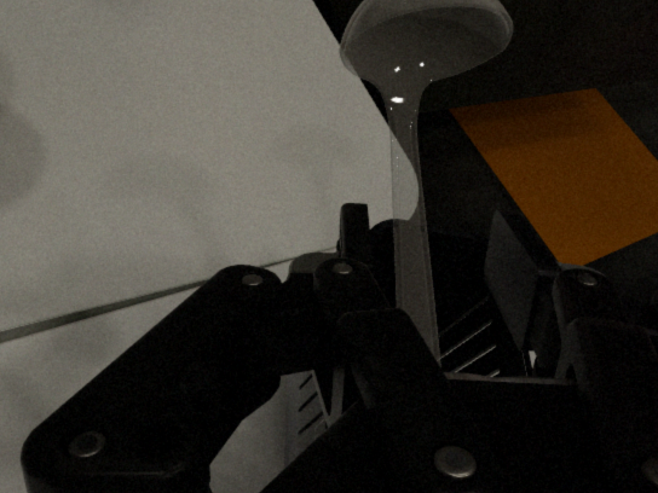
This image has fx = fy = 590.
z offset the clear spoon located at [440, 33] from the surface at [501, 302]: 2.6 inches
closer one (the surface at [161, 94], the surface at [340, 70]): The surface at [161, 94]
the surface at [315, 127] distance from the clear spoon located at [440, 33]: 7.5 inches
